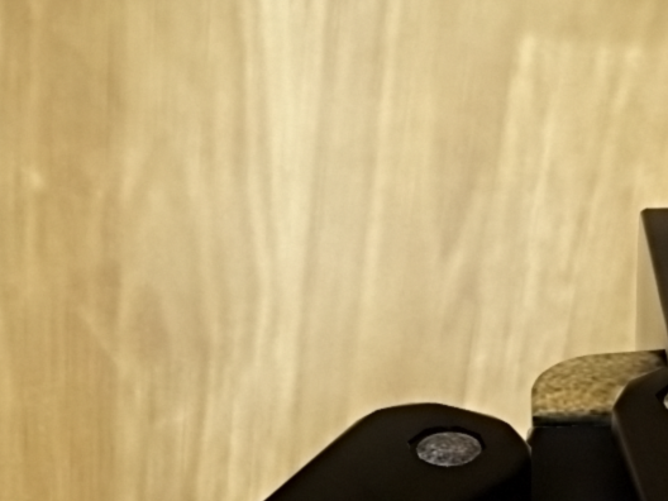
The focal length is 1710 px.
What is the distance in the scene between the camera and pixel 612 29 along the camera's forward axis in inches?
9.39

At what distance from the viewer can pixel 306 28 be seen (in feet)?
0.79

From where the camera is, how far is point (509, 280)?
0.26 m

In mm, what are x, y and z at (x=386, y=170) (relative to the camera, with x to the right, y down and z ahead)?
(8, -12, 250)

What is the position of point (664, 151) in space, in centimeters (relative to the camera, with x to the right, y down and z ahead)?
(4.8, -1.4, 24.6)

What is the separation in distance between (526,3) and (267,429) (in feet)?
0.26

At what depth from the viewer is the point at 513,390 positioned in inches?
10.43

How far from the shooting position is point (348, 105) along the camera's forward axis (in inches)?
9.69

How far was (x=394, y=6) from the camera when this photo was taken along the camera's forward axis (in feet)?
0.79

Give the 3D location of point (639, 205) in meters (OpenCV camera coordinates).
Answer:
(0.045, -0.007, 0.250)

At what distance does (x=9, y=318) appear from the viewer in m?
0.27

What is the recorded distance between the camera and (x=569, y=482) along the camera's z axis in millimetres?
126

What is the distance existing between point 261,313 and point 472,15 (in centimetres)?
5.7

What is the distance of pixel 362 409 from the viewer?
0.880ft
